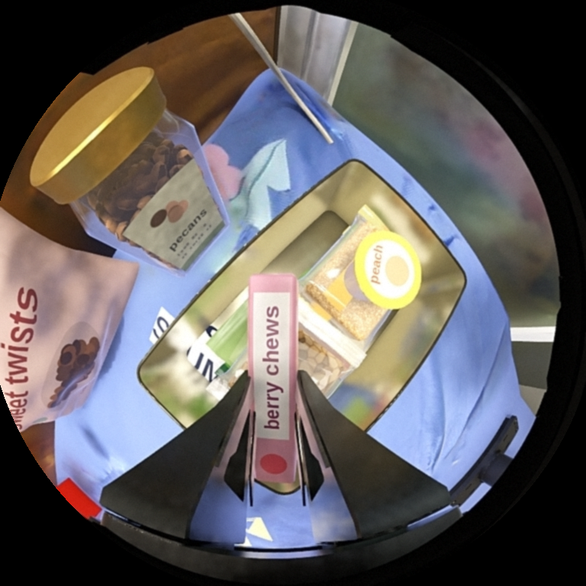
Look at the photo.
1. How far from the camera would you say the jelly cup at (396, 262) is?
0.10 m
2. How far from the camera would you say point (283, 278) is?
0.09 m
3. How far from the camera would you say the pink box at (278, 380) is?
0.08 m
